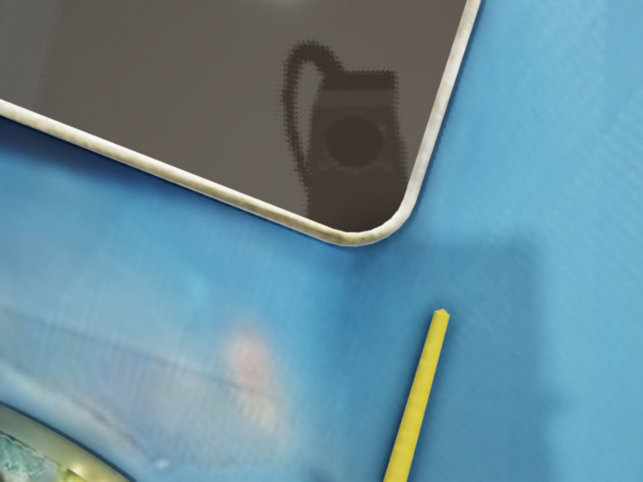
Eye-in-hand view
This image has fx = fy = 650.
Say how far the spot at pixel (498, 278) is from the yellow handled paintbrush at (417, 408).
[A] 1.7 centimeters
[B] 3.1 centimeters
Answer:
[B] 3.1 centimeters
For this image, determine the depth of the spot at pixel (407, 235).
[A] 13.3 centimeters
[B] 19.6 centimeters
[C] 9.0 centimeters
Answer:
[A] 13.3 centimeters
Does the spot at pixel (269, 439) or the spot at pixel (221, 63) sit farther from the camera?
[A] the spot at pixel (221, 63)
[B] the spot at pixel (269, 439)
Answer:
[B] the spot at pixel (269, 439)
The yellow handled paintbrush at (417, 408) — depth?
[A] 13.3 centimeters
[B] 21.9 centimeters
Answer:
[A] 13.3 centimeters
